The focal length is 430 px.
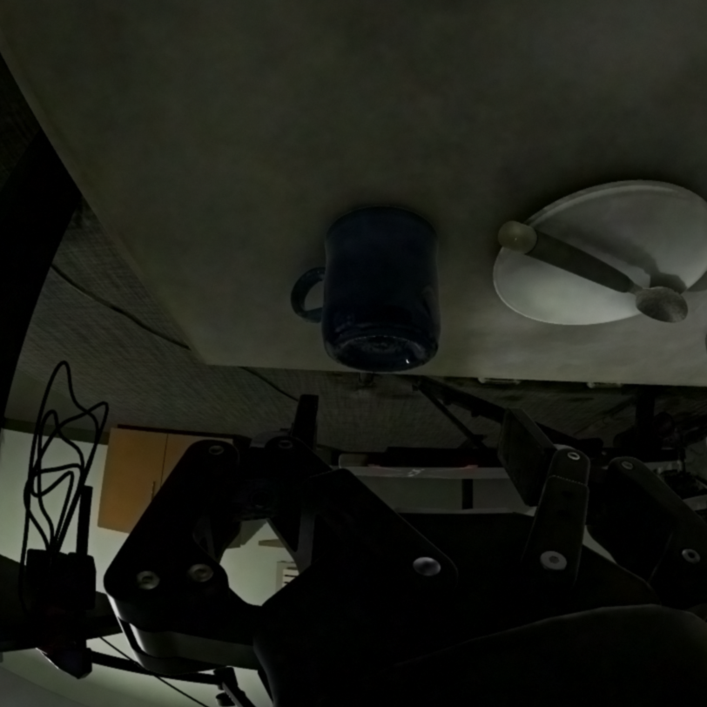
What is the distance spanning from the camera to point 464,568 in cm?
7.7

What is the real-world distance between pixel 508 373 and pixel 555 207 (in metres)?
0.254

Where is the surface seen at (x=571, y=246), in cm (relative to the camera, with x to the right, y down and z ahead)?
(10.8, -5.3, 19.1)

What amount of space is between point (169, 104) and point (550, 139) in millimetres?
160

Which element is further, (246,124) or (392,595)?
(246,124)

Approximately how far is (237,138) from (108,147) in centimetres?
6.4

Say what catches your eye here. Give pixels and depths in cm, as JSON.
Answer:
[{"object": "spoon", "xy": [517, 237], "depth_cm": 18.1}, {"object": "blue mug", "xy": [393, 323], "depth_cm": 18.2}]

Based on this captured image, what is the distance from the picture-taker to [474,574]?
75mm

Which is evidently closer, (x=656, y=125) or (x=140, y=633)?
(x=140, y=633)

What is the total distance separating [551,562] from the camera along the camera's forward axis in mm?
70

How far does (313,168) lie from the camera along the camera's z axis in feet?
0.600

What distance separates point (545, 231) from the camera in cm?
19.8

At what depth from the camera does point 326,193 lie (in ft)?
0.651

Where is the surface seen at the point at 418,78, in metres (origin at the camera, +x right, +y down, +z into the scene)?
(0.024, -0.102, 0.137)

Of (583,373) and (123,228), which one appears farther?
(583,373)

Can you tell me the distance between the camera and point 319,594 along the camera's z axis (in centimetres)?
6.9

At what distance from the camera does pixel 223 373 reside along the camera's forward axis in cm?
175.4

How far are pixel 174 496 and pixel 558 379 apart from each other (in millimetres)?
415
